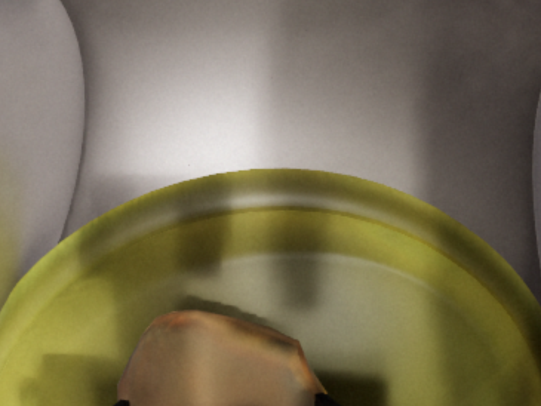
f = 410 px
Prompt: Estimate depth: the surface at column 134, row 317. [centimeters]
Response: around 13.3 centimeters

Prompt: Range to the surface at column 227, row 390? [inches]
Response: around 3.9 inches

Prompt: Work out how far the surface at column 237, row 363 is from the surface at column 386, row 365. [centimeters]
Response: around 6.2 centimeters

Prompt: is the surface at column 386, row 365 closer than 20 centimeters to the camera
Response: yes

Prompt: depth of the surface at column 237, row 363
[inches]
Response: around 3.9 inches

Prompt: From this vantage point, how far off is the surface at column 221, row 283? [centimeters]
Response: around 13.6 centimeters

